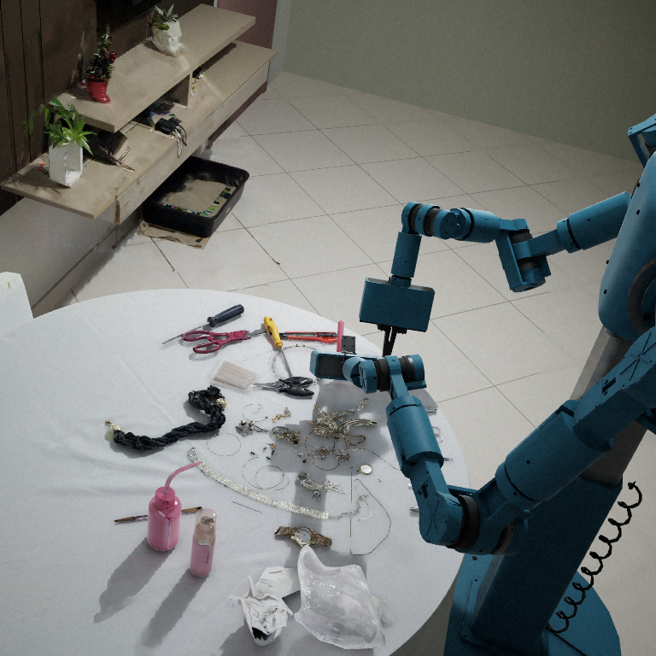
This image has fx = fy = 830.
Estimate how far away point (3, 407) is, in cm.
153.1
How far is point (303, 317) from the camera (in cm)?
190.0
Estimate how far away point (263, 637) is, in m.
1.192
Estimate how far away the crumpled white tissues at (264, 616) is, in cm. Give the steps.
Real size ≈ 7.9 cm
Edge pixels: (243, 595), (280, 632)
Size in the image = sqrt((280 - 243)^2 + (632 - 595)^2) = 52 px
Distance from the camera = focal length * real size / size in the image = 830 * 7.9 / 52 = 126.1 cm
